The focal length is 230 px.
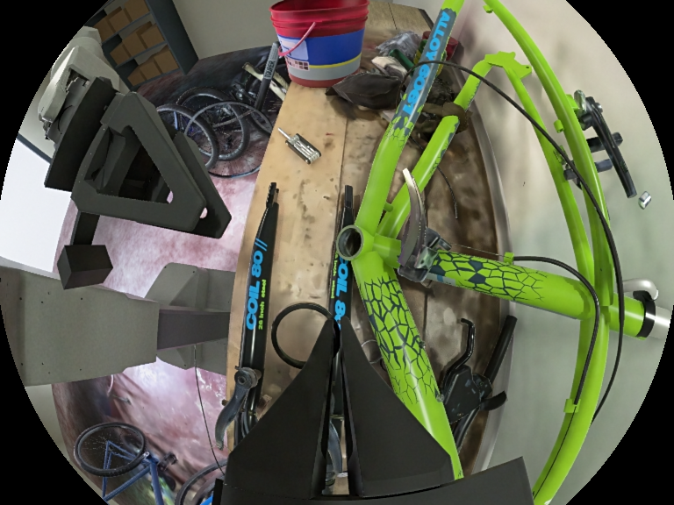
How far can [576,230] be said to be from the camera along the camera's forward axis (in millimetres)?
151

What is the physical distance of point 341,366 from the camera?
0.091 metres

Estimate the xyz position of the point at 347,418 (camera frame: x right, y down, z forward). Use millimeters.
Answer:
(4, 66, 77)

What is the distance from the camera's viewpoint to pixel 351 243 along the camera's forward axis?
0.306 meters

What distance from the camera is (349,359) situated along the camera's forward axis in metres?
0.070

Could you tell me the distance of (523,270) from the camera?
6.44 inches

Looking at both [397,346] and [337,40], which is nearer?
[397,346]

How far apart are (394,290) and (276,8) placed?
0.593 metres

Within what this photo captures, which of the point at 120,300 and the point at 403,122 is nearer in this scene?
the point at 403,122

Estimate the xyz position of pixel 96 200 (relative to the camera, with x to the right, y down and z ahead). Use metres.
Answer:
(-0.117, -0.025, 0.069)

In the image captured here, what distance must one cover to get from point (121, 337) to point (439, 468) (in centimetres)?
58.4

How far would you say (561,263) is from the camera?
0.135m

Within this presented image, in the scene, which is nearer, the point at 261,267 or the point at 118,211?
the point at 118,211

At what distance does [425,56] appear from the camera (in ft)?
0.644

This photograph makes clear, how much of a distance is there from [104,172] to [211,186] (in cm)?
6.4

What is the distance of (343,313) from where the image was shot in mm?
283

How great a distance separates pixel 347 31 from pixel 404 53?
0.259 metres
